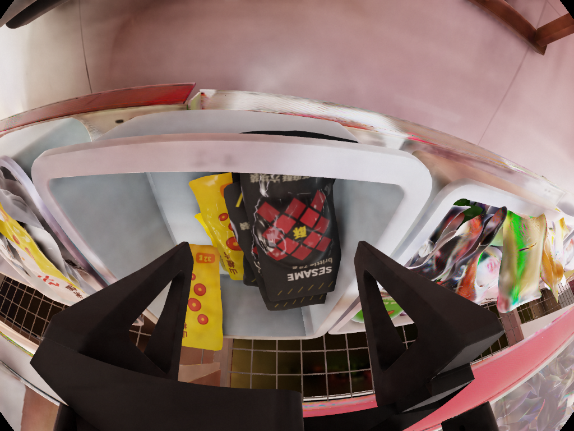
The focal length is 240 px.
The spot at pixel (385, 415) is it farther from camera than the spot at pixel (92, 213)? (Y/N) N
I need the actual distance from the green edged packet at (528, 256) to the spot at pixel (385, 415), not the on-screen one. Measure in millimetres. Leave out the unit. 212
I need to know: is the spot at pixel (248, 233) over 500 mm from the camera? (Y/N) N
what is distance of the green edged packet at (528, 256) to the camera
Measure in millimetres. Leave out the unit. 142
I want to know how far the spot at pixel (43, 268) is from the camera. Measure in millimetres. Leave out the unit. 135
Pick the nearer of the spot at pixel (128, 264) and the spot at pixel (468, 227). spot at pixel (468, 227)
